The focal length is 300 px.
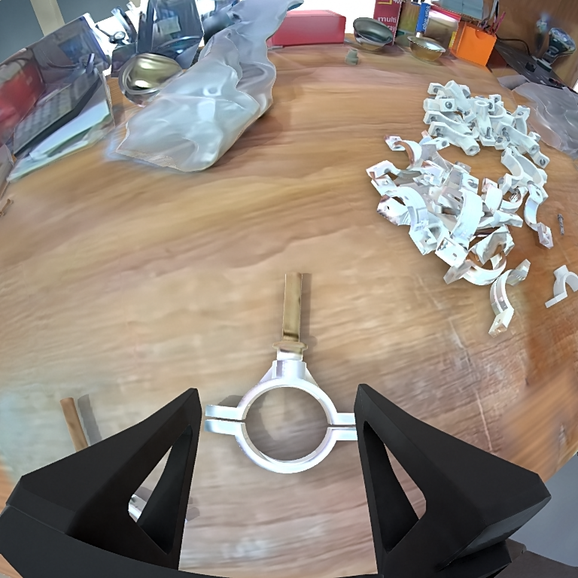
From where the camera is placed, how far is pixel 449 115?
0.30 meters

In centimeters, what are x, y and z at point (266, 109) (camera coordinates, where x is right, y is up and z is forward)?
(-2.7, 21.4, 30.6)

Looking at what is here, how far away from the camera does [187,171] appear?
0.26m

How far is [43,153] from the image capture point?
0.27m

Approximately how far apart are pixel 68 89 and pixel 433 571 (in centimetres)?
61.2

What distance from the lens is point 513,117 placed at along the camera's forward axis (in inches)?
10.66

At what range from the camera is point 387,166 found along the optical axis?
24.1 centimetres

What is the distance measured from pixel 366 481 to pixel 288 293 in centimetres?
12.7

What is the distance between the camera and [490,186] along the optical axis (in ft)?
0.77

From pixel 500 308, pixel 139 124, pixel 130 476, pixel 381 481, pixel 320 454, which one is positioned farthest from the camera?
pixel 139 124

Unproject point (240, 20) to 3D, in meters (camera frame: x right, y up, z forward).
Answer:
(-0.060, 0.330, 0.253)

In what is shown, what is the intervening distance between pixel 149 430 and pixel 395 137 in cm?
33.8

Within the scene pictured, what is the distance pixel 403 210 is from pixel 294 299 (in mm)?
119

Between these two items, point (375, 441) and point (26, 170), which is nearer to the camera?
point (375, 441)

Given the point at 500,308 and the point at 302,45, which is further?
the point at 302,45

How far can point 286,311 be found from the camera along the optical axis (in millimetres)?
188

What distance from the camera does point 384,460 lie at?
86mm
